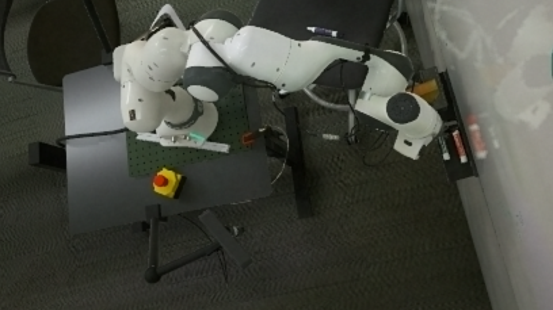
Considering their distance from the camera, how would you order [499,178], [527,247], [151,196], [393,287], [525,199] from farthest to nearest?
[393,287]
[151,196]
[499,178]
[527,247]
[525,199]

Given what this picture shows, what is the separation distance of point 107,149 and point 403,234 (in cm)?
130.1

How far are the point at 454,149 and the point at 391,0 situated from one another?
58.6 cm

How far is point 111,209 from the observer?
5.705ft

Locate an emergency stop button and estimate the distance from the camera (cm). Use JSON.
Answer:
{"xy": [164, 183], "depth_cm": 159.3}

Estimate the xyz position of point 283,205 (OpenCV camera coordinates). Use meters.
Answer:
(0.037, 0.243, 2.429)

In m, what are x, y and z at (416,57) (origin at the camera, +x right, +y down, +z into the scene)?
(0.672, -0.467, 2.367)

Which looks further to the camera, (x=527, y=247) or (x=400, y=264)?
(x=400, y=264)

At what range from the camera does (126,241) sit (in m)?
2.653

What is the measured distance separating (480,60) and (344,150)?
1.551 metres

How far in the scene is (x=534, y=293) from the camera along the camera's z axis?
91.9cm

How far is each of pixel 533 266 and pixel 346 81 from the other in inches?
36.78

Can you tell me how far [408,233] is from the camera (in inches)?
87.62

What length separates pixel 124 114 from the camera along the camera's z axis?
130.9 centimetres

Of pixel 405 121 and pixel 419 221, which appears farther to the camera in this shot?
pixel 419 221

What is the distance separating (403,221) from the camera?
2243 mm

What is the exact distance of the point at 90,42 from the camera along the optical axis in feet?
7.791

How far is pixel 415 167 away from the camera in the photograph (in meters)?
2.271
